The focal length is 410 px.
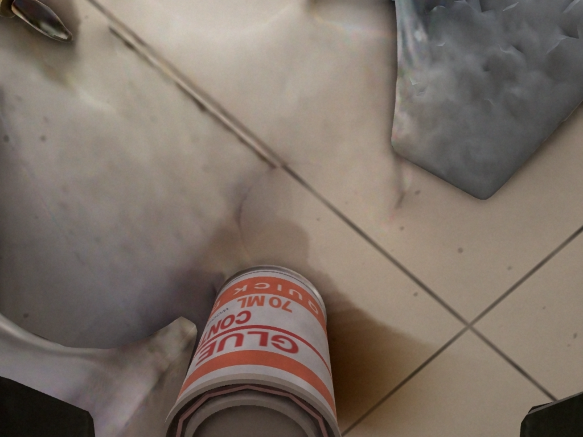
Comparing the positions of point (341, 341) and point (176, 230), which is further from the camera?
point (341, 341)

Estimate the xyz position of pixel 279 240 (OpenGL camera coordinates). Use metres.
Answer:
(-0.007, -0.013, -0.238)

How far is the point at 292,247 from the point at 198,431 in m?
0.110

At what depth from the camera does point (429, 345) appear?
0.258 metres

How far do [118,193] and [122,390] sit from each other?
10.4 centimetres

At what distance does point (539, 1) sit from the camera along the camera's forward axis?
0.600 feet

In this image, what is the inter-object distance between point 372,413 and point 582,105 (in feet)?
0.721

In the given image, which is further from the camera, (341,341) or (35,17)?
(341,341)

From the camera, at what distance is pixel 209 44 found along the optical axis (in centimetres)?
20.7

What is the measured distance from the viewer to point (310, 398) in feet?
0.490

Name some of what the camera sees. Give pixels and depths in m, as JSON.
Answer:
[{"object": "orange white can", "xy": [291, 324], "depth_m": 0.189}]

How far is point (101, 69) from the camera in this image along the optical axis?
0.212m

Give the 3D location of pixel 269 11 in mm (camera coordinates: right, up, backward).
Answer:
(-11, 101, -202)

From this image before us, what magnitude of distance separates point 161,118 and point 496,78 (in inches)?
6.61

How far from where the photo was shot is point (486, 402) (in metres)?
0.270

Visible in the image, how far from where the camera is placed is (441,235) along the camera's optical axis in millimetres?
236

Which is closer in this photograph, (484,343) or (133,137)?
(133,137)

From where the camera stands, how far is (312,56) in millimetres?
208
